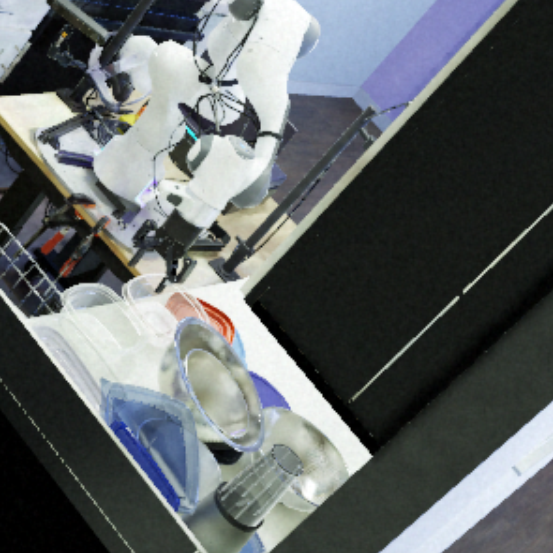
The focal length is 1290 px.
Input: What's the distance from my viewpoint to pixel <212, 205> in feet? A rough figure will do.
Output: 9
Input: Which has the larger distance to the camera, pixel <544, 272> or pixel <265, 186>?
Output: pixel <265, 186>
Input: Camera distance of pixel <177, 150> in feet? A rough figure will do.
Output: 12
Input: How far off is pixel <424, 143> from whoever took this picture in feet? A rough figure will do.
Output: 6
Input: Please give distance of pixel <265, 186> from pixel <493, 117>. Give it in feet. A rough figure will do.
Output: 3
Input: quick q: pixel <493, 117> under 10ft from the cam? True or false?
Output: true
